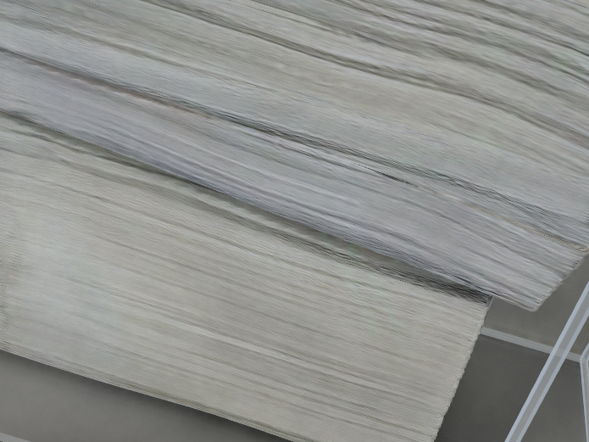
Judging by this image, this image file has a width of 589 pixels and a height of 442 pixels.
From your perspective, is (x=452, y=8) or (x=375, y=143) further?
(x=375, y=143)

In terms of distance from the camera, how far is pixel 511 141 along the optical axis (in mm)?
154

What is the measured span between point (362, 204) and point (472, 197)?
0.98 inches

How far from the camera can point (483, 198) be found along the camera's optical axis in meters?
0.166

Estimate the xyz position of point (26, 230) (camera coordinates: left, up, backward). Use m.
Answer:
(0.076, -0.003, -0.224)

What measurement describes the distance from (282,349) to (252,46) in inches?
3.96

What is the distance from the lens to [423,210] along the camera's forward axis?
17.1 cm

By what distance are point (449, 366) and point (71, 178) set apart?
0.115 meters

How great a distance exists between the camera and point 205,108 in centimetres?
16.9

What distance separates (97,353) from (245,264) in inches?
2.79

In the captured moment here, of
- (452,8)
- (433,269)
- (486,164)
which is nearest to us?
(452,8)

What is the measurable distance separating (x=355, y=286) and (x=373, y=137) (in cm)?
5.4

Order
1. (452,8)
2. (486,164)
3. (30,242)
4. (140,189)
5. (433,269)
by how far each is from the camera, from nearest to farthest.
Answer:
1. (452,8)
2. (486,164)
3. (433,269)
4. (140,189)
5. (30,242)

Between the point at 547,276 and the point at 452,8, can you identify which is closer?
the point at 452,8

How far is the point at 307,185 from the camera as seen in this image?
176mm

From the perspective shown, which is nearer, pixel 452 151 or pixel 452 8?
pixel 452 8

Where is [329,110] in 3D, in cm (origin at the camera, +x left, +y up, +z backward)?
(-0.7, 2.3, -16.2)

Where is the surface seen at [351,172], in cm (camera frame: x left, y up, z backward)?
(-1.3, 1.1, -17.1)

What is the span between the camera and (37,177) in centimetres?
21.1

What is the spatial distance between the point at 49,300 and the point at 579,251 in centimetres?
15.7

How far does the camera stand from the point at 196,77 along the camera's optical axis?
16.5 cm

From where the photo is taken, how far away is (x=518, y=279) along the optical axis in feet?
0.573

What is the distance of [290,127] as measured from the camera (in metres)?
0.167
